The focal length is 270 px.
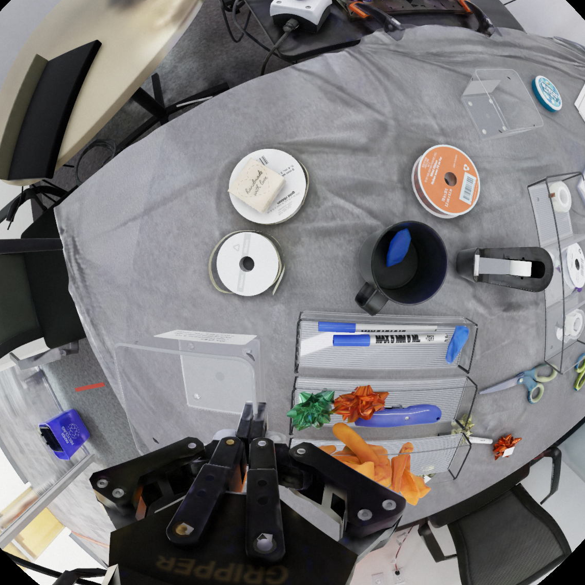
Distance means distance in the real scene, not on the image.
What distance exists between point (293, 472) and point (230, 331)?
28.9cm

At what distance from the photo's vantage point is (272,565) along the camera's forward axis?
0.171 feet

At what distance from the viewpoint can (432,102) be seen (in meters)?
0.301

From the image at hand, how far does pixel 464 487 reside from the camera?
40.0 cm

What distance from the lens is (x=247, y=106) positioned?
32.6 centimetres

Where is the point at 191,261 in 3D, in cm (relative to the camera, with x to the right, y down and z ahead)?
(-14.4, -4.3, 36.8)

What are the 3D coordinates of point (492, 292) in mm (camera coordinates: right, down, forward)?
(307, 3, 338)

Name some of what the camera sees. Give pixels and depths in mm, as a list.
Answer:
- clear bin [498, 106]: 282 mm
- laptop [46, 106]: 339 mm
- black mug [409, 281]: 315 mm
- emergency stop box [304, 8]: 239 mm
- blue utility knife [398, 413]: 321 mm
- blue bin [66, 427]: 1192 mm

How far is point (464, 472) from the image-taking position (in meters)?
0.393

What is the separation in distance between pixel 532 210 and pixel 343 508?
0.490 meters

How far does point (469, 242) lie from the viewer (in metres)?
0.331

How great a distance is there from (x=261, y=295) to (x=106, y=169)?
0.350m

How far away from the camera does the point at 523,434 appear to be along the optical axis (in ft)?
1.221

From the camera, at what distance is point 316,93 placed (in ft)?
1.034

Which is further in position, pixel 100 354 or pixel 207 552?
pixel 100 354

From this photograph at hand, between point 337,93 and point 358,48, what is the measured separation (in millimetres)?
109

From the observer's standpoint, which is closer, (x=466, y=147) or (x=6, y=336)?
(x=466, y=147)
